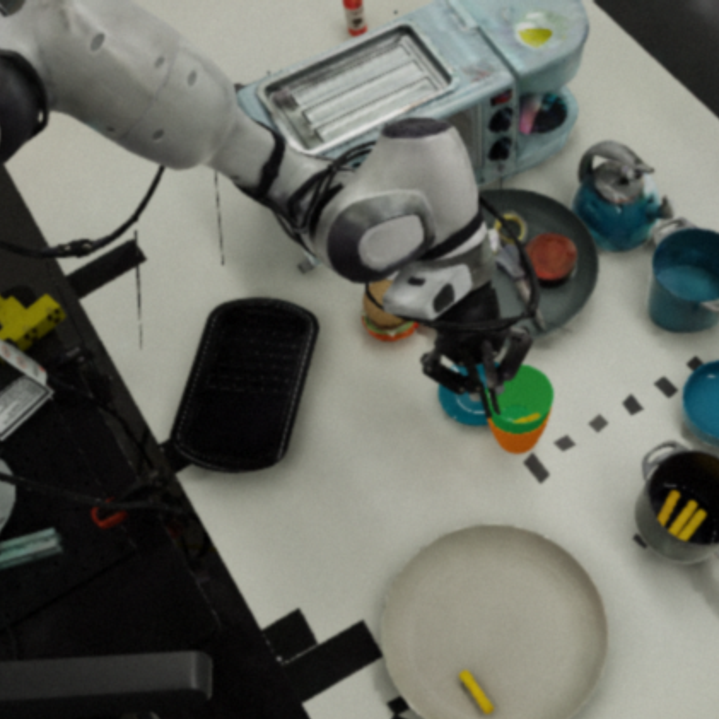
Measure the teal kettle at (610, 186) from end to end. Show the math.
Actual size ≈ 14.6 cm
Edge pixels: (586, 150), (647, 240)
Size in pixels = √((647 − 586)² + (240 − 150)²) = 109 px
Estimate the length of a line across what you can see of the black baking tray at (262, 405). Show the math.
Actual size ≈ 15.2 cm
Edge pixels: (191, 370), (300, 399)
Size in pixels = √((300 − 191)² + (399 − 370)²) = 113 px
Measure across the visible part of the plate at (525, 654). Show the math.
Actual size ≈ 25.3 cm
Edge pixels: (381, 633), (609, 633)
Size in pixels = 609 − 381 = 228 px
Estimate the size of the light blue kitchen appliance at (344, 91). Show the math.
Actual size ≈ 23.1 cm
Edge pixels: (275, 124), (437, 49)
Size in pixels = √((437 − 275)² + (124 − 49)²) = 179 px
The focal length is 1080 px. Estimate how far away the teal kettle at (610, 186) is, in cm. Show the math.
Distance = focal length × actual size / size in pixels = 1080 × 14.6 / 109 = 144.7 cm
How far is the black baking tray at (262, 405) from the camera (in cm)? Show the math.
Distance = focal length × actual size / size in pixels = 1080 × 15.2 / 113 = 145.3 cm
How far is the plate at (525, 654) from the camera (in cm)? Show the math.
Distance = focal length × actual size / size in pixels = 1080 × 25.3 / 228 = 119.8 cm
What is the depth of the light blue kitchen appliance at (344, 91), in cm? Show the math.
Distance = focal length × actual size / size in pixels = 1080 × 23.1 / 179 = 139.4 cm
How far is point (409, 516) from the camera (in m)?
1.310
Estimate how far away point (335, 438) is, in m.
1.373
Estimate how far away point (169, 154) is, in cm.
93.9
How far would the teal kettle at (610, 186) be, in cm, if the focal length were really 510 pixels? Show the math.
Distance = focal length × actual size / size in pixels = 510 × 14.6 / 109 = 68.3 cm
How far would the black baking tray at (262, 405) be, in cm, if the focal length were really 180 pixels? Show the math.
Distance = focal length × actual size / size in pixels = 180 × 15.2 / 113 = 24.2 cm
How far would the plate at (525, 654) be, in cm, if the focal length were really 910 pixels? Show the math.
Distance = focal length × actual size / size in pixels = 910 × 25.3 / 228 = 101.0 cm
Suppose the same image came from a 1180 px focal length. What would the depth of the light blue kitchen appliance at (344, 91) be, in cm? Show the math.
Distance = focal length × actual size / size in pixels = 1180 × 23.1 / 179 = 152.3 cm
